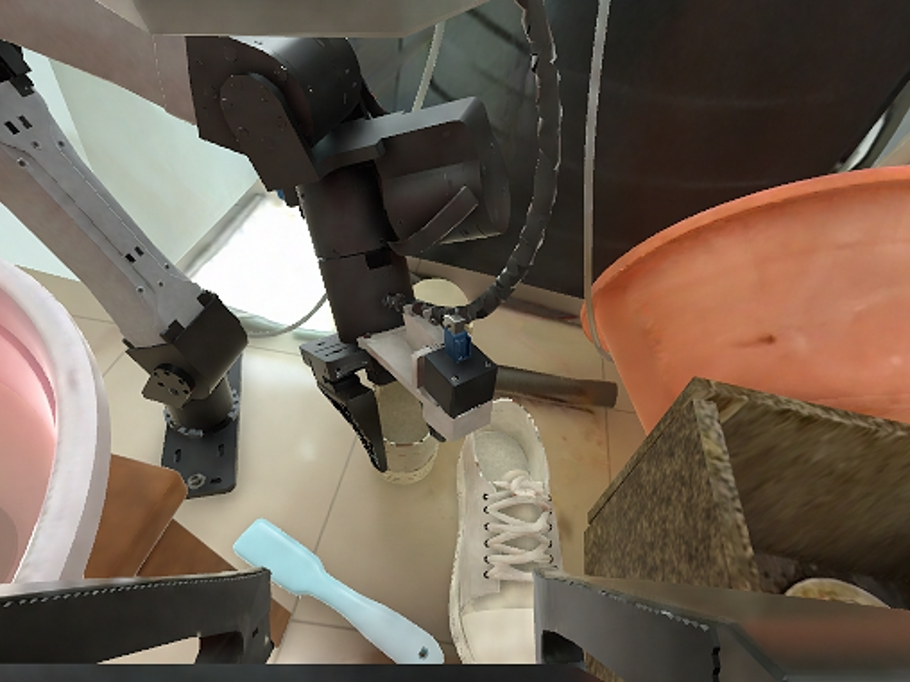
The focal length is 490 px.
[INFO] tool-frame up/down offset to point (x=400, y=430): down by 2.5 centimeters
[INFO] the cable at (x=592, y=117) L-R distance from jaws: right by 11.7 centimeters
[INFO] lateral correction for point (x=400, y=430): left
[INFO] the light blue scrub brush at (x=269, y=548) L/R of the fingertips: left
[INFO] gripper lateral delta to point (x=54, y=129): left by 27.7 centimeters
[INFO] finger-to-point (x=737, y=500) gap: 27.6 centimeters
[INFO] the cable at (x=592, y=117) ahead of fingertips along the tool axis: 30.8 centimeters
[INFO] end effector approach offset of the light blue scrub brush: 34.2 centimeters
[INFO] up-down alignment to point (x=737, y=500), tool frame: down by 3.8 centimeters
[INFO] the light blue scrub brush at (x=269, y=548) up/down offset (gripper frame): down by 11.9 centimeters
